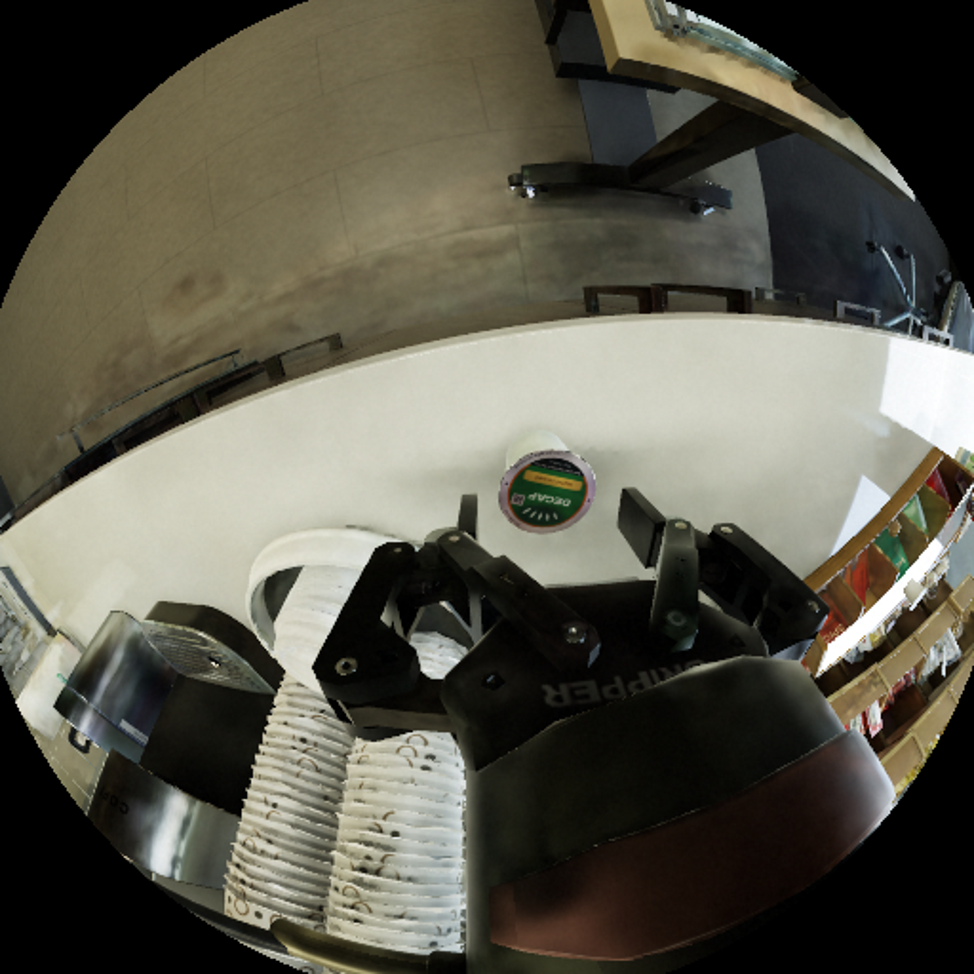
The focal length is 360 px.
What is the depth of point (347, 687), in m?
0.063
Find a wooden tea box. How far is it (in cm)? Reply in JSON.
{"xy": [881, 577], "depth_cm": 22.0}
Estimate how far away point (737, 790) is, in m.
0.021
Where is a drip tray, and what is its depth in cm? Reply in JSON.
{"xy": [191, 647], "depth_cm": 28.0}
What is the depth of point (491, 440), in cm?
21.3
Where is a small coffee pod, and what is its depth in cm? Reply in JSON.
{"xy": [533, 470], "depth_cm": 17.2}
